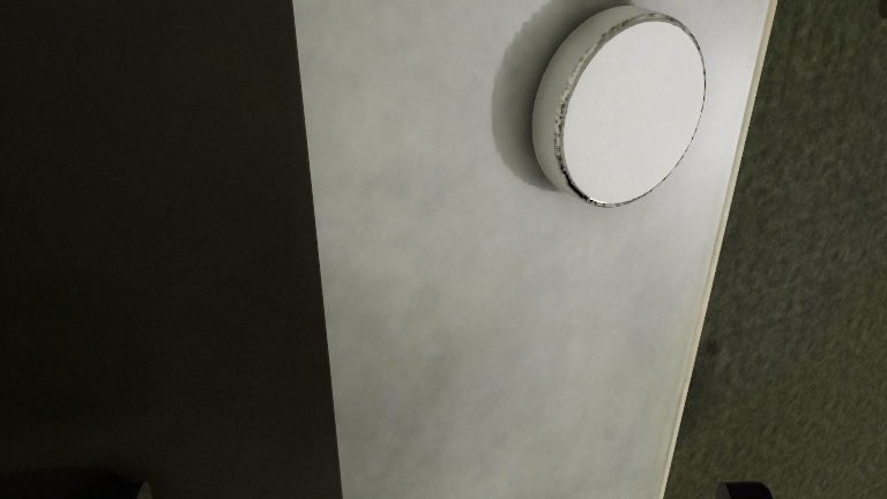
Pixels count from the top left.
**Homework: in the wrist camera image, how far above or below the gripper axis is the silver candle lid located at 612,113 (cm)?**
up: 1.1 cm

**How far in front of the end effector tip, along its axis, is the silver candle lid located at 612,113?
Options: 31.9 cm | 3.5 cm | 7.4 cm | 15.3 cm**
15.3 cm

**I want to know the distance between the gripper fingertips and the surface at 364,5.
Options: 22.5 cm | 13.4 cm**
13.4 cm

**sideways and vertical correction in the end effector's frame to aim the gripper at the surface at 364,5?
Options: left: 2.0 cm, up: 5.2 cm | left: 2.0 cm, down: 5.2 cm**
left: 2.0 cm, up: 5.2 cm

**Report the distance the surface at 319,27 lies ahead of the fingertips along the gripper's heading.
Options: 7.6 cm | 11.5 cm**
11.5 cm

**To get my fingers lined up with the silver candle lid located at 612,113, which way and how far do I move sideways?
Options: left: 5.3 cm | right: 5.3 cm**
right: 5.3 cm

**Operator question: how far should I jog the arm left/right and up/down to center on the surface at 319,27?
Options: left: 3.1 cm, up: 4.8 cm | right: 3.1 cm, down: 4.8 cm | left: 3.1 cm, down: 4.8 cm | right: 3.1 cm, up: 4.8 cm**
left: 3.1 cm, up: 4.8 cm

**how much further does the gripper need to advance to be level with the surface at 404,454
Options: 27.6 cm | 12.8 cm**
12.8 cm

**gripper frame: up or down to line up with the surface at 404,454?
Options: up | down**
down

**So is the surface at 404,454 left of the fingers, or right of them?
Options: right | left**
left

